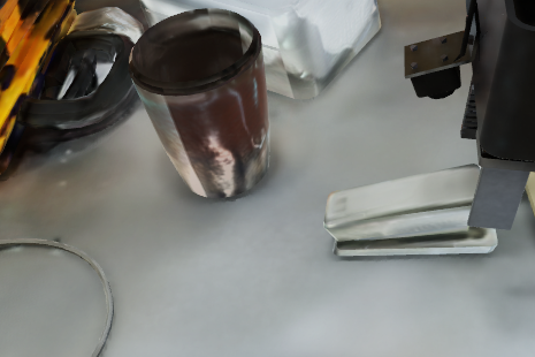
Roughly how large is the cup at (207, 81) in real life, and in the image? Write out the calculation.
Physical size ≈ 13.3 cm
Endpoints: (176, 14), (255, 184)
Size in the image = √((255 - 176)² + (184 - 14)²) = 187 px
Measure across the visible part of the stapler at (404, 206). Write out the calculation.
Physical size ≈ 4.9 cm
Endpoints: (399, 178), (414, 254)
Size in the image = √((414 - 399)² + (254 - 178)²) = 77 px
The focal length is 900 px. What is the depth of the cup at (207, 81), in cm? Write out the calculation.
Depth = focal length × physical size / size in the image = 900 × 13.3 / 187 = 64.0 cm
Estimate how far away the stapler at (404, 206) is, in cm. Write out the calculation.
Depth = focal length × physical size / size in the image = 900 × 4.9 / 77 = 57.3 cm
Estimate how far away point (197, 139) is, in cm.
59.5
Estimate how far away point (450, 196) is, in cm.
53.9
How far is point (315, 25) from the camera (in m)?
0.679
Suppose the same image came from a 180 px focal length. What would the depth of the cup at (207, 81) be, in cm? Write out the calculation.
Depth = focal length × physical size / size in the image = 180 × 13.3 / 187 = 12.8 cm
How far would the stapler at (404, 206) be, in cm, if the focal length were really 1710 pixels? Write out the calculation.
Depth = focal length × physical size / size in the image = 1710 × 4.9 / 77 = 108.8 cm
